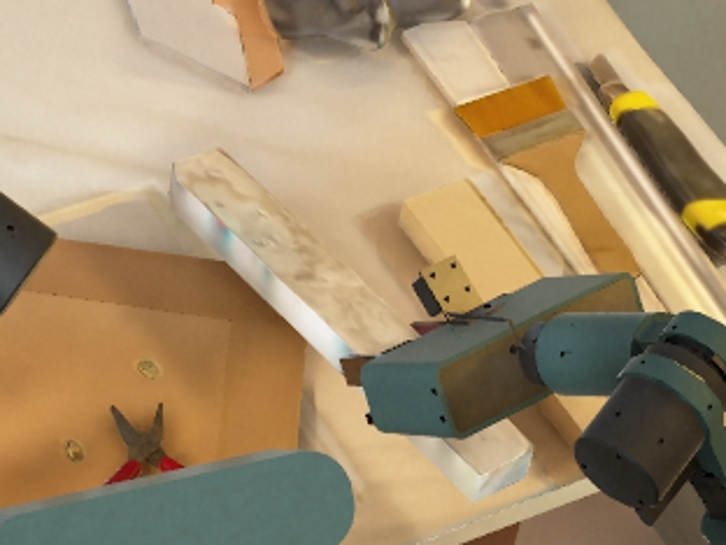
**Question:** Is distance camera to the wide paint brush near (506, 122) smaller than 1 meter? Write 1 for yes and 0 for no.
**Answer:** 0

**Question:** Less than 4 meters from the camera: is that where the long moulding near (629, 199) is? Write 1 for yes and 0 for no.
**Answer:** 1

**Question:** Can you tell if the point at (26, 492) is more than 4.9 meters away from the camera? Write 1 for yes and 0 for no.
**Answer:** 0

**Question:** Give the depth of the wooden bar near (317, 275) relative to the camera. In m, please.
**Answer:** 2.19 meters

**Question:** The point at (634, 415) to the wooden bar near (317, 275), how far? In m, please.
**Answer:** 0.36 meters

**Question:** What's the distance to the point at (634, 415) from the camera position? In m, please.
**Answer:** 1.88 meters

